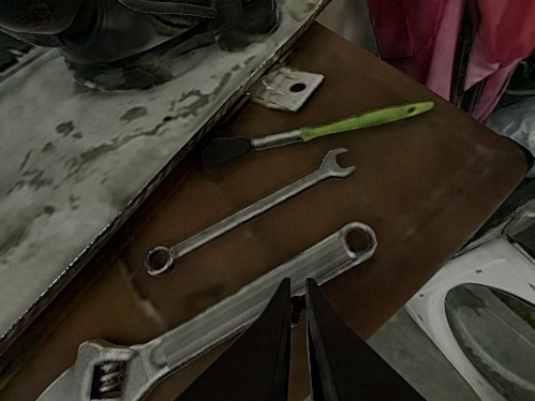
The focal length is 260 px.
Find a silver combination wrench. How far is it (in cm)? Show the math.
Pixel: (261, 207)
Opposite edges: (145, 267), (338, 165)
Span in the image = sqrt((338 - 145)^2 + (267 - 165)^2) = 218 px
Real span ≈ 13.0 cm
Distance = focal length * real span / span in the image = 260 * 13.0 / 218 = 15.5 cm
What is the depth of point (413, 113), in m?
0.182
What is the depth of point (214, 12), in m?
0.184
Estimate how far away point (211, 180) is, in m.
0.175
